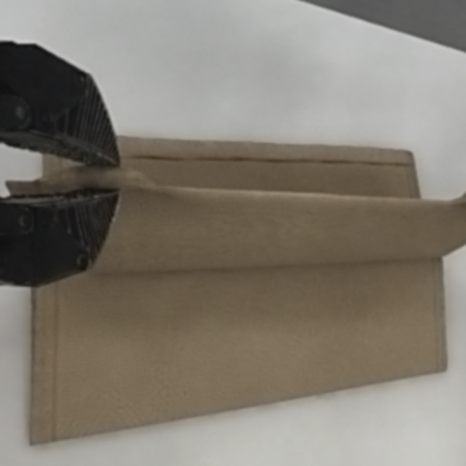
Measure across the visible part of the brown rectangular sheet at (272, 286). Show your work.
True span ≈ 21.1 cm
Opposite edges: (248, 141), (292, 399)
Span in pixels = √((292 − 248)² + (399 − 141)²) = 262 px
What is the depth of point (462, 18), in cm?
168.2
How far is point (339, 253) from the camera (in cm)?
32.6
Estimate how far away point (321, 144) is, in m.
0.373
